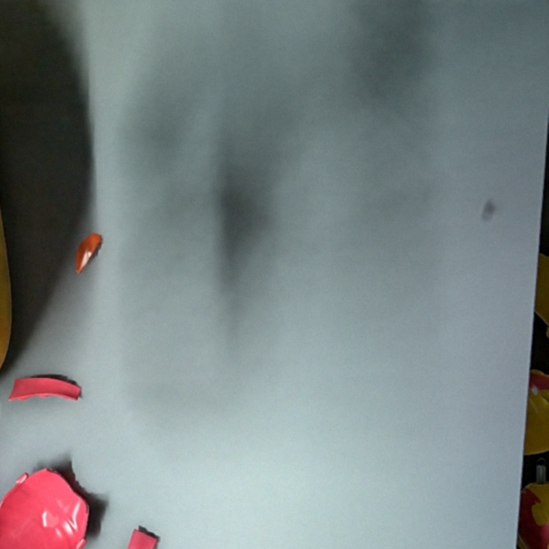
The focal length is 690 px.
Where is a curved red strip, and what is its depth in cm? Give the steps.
Position in the image: (26, 386)
Endpoints: (12, 389), (80, 388)
Size in pixels = √((80 − 12)² + (389 − 388)²) = 68 px
Real size ≈ 3.1 cm
Depth = focal length × real size ÷ size in pixels = 690 × 3.1 ÷ 68 = 31.5 cm
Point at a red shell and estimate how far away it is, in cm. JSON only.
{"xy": [22, 523], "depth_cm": 30.0}
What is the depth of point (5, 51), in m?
0.31
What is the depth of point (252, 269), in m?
0.28
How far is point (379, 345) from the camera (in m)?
0.27
